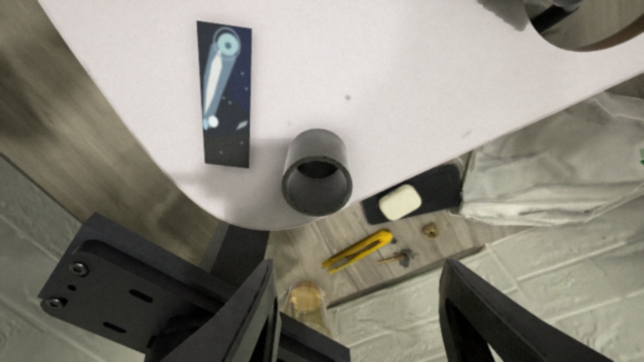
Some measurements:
Measured from the camera, the farther of the dark rectangular strip at <231, 90> and the yellow utility knife at <380, 241> is the yellow utility knife.
The nearer to the camera, of the short grey pipe ring at <327, 194> and the white earbud case at <404, 199>, is the short grey pipe ring.
The range from the camera to the clear plastic drink cup at <304, 304> is 522 millimeters.
The range from the camera to the spot at <488, 276> is 496 millimeters.
The picture puts the spot at <490, 29> at a depth of 147 millimeters.
